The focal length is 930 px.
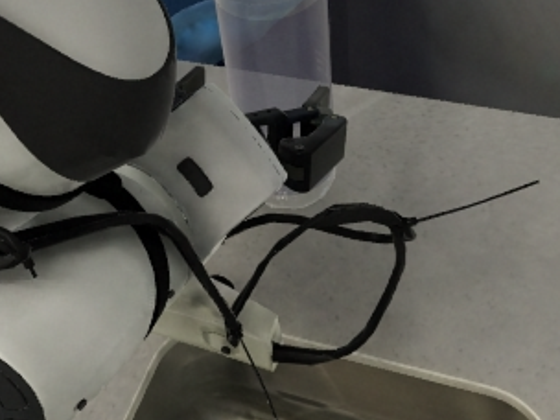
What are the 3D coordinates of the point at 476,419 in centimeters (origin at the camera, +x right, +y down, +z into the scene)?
(13.6, 14.7, 67.0)

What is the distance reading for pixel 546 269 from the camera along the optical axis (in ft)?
2.21

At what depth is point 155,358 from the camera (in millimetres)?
652

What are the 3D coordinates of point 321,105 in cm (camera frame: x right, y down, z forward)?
(2.6, -6.8, 62.1)

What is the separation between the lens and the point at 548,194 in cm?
71.8

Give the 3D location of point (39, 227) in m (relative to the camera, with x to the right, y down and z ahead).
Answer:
(-0.103, 0.008, 0.392)

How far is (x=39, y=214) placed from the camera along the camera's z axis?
41.7cm

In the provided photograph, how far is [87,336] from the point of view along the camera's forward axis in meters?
0.39

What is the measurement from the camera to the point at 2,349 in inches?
14.00

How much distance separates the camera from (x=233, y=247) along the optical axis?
0.71 metres

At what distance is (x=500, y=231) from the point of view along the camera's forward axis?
700 millimetres

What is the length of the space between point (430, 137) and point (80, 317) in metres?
0.44

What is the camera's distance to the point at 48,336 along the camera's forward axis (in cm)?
37.0
